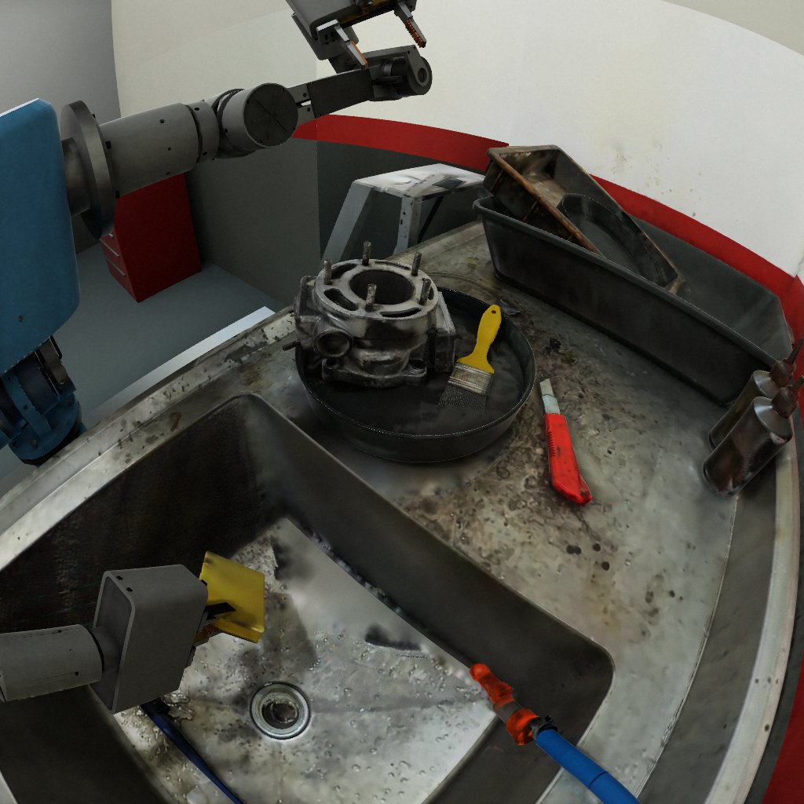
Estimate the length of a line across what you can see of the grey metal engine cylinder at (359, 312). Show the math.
Real size ≈ 17.1 cm
Endpoints: (293, 304), (453, 325)
Size in pixels = √((453 − 293)² + (325 − 304)²) = 161 px
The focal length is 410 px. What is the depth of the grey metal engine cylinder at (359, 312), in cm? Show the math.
Distance from the camera = focal length × real size / size in pixels = 410 × 17.1 / 161 = 43.5 cm
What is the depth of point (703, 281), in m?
0.653
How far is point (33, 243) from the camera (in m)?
0.242
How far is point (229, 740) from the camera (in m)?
0.394
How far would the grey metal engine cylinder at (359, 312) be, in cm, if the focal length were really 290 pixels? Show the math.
Distance from the camera = focal length × real size / size in pixels = 290 × 17.1 / 161 = 30.8 cm
